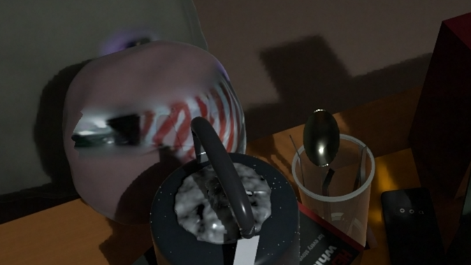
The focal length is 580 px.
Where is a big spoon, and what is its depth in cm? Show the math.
Position in the image: (320, 143)
Edge pixels: (304, 147), (338, 147)
Apparent size = 338 − 304 = 34 px
Actual size ≈ 4.4 cm
Distance from the camera = focal length × actual size ÷ apparent size = 580 × 4.4 ÷ 34 = 75.1 cm
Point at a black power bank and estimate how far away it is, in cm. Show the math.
Position in the image: (420, 222)
Edge pixels: (387, 244), (440, 236)
Apparent size = √((440 − 387)² + (244 − 236)²) = 54 px
Actual size ≈ 7.4 cm
Distance from the camera = focal length × actual size ÷ apparent size = 580 × 7.4 ÷ 54 = 79.5 cm
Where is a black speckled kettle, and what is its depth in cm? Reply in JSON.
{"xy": [254, 261], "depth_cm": 51.3}
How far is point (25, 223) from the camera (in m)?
0.847
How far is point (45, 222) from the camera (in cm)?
84.7
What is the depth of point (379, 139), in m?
0.948
